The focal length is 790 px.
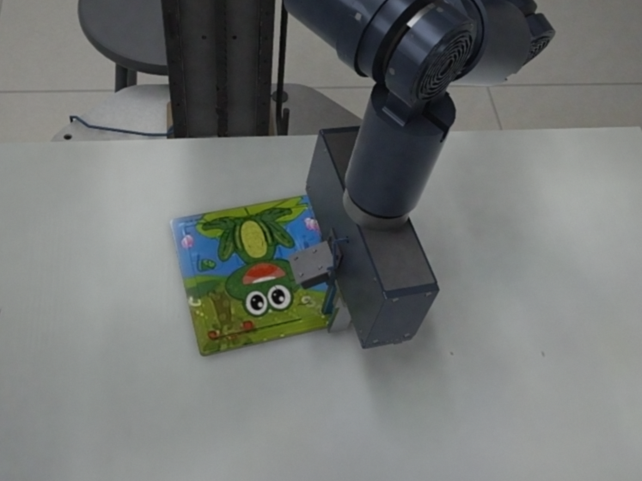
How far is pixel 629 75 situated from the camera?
206.1cm

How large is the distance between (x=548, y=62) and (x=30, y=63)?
4.272ft

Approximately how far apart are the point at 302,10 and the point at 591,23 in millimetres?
1911

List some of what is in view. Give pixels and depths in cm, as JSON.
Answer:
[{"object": "frog puzzle board", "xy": [308, 315], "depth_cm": 72.4}]

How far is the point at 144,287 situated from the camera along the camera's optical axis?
0.730 meters

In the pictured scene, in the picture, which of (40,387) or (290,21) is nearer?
(40,387)

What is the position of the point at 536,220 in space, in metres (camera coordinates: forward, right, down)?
(0.812, 0.224, -0.021)

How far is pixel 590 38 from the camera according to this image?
2.133 m

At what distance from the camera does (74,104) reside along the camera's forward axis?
1835mm

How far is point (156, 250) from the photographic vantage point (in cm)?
75.4

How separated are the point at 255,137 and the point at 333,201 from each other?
25.6 centimetres

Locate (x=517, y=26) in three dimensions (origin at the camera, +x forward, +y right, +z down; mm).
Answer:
(603, 153, -166)

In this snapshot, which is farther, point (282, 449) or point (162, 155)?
point (162, 155)

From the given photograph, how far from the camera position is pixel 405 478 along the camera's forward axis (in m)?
0.648

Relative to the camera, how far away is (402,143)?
49.5 centimetres

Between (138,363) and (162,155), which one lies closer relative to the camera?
(138,363)

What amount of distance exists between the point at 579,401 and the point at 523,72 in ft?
4.865

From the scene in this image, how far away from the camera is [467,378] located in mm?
704
